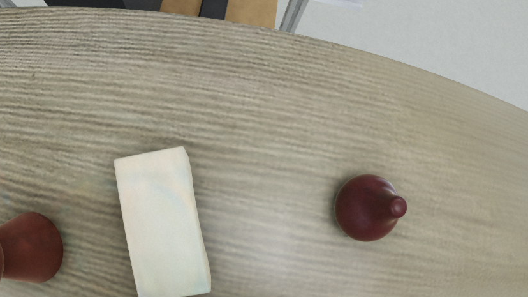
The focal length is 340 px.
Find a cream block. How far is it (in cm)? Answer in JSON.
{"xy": [153, 227], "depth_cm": 13.1}
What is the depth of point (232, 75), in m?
0.169
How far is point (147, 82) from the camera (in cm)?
16.8
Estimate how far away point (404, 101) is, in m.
0.169
